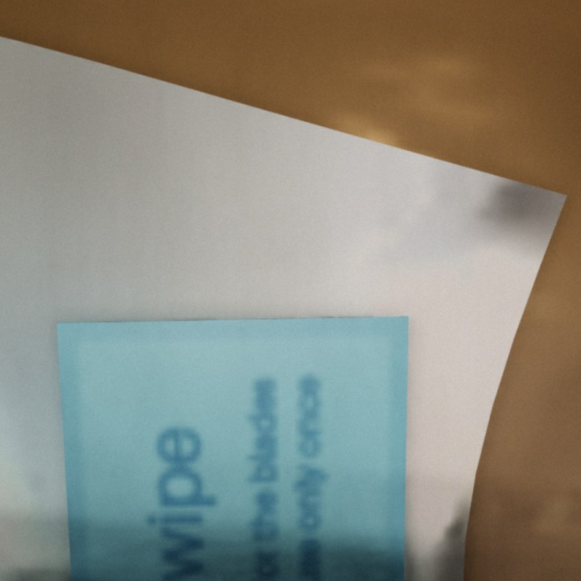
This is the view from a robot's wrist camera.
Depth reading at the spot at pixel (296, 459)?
7.9 centimetres

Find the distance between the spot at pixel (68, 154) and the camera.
7.6 centimetres

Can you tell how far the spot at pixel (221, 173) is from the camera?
7.8 centimetres

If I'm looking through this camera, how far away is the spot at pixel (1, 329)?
7.6 centimetres

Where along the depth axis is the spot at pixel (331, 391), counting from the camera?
7.9 centimetres

